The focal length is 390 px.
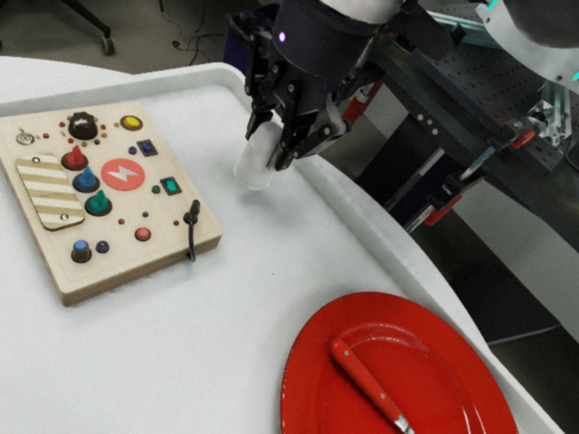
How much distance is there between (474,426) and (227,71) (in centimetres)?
52.4

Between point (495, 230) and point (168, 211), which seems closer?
point (168, 211)

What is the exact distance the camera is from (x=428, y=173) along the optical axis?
137.1 cm

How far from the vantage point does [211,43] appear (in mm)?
1923

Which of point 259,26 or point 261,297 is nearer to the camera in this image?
point 261,297

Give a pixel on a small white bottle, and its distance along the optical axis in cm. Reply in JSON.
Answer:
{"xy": [268, 134], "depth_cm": 38.6}

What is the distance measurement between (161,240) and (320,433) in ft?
0.718

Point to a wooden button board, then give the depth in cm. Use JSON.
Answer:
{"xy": [73, 193], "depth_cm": 34.4}

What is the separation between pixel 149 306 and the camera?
1.139 feet

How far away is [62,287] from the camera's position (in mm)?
302

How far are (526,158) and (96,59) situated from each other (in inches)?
63.83

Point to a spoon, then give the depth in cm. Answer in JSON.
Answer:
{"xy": [345, 355], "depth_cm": 36.6}

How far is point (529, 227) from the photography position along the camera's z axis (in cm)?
166.9

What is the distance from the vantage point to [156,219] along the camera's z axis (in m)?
0.367

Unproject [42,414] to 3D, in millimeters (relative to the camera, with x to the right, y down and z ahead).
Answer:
(-175, 140, 277)

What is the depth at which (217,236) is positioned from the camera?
15.09 inches

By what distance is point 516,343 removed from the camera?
5.061 feet

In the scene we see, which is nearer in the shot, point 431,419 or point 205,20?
point 431,419

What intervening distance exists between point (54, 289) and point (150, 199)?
112mm

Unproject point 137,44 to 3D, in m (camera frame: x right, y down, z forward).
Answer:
(-0.667, -0.754, 1.707)
